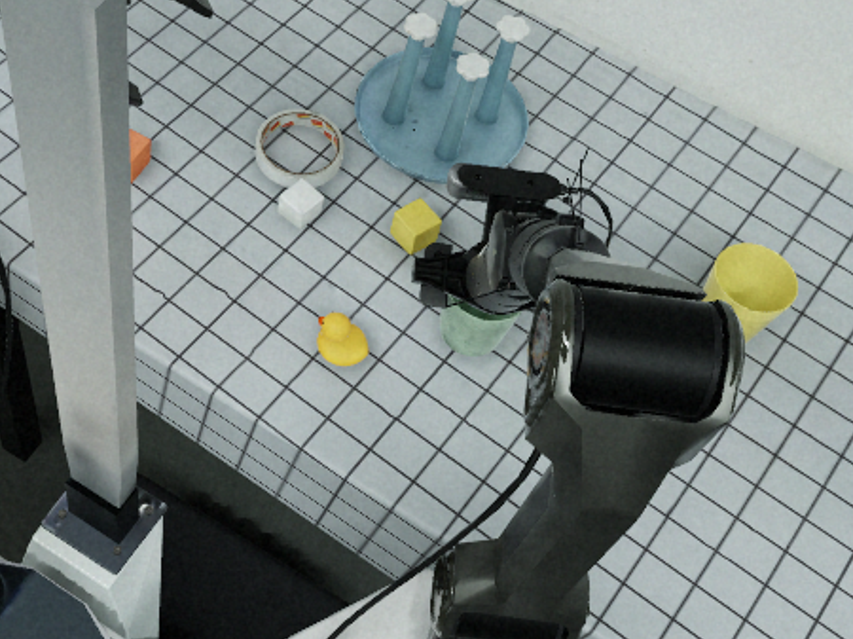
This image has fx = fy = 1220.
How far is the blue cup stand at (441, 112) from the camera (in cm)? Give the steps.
Actual size ≈ 18.5 cm
Edges: (402, 172), (507, 15)
Apparent size = √((507 - 402)² + (172 - 15)²) = 189 px
Depth = focal length × actual size / apparent size = 1220 × 18.5 / 189 = 119.4 cm
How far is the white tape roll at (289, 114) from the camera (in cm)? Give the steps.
Actual size ≈ 8.8 cm
Edges: (255, 148), (342, 148)
Apparent size = 342 - 255 = 87 px
Depth = focal length × actual size / apparent size = 1220 × 8.8 / 87 = 123.4 cm
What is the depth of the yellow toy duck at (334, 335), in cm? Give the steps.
Actual size ≈ 5.3 cm
Edges: (318, 319), (360, 361)
Apparent size = √((360 - 318)² + (361 - 319)²) = 59 px
Depth = focal length × actual size / apparent size = 1220 × 5.3 / 59 = 109.6 cm
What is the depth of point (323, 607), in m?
1.557
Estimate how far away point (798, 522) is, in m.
1.065
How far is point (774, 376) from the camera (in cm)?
114.4
